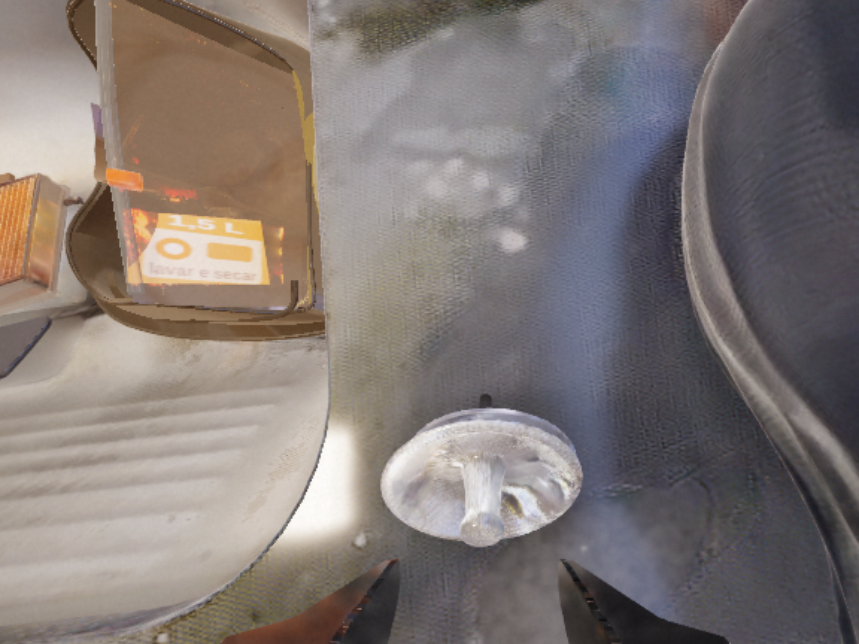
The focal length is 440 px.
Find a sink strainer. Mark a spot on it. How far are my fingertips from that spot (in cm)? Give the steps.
Where the fingertips would meet: at (478, 574), depth ≈ 8.2 cm
Sink strainer: at (467, 461), depth ≈ 13.0 cm
Forward = object depth − fingertip depth = 13.0 − 8.2 = 4.8 cm
Right of the fingertips ≈ -0.4 cm
Down from the fingertips ≈ -0.6 cm
Total distance = √(forward² + right² + down²) = √(4.8² + (-0.4)² + (-0.6)²) = 4.9 cm
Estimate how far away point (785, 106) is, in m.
0.110
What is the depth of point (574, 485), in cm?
12.9
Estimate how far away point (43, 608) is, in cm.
19.0
